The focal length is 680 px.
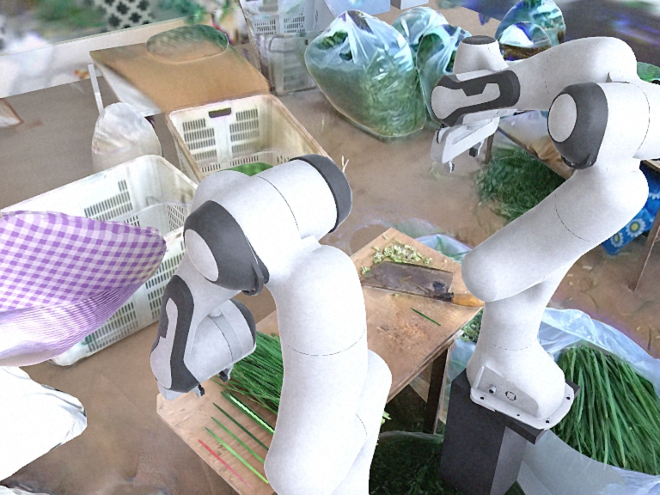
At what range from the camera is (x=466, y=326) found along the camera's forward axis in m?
1.94

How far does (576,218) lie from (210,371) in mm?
620

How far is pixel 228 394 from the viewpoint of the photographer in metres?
1.45

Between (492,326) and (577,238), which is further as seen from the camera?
(492,326)

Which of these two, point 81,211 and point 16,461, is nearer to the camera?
point 16,461

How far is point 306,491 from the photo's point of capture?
87.1cm

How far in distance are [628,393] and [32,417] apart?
1408 mm

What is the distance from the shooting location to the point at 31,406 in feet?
4.98

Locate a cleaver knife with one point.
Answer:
(420, 276)

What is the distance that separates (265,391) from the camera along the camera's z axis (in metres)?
1.42

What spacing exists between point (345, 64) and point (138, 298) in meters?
1.43

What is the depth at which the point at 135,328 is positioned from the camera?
7.422ft

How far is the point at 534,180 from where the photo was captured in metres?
2.90

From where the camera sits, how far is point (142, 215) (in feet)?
8.43

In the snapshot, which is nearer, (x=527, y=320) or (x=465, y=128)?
(x=527, y=320)

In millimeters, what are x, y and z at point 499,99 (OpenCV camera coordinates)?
(290, -253, 1165)

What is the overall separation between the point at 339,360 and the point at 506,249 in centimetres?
45.8

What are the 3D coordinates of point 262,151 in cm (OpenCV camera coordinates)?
(-29.9, -42.5, 302.2)
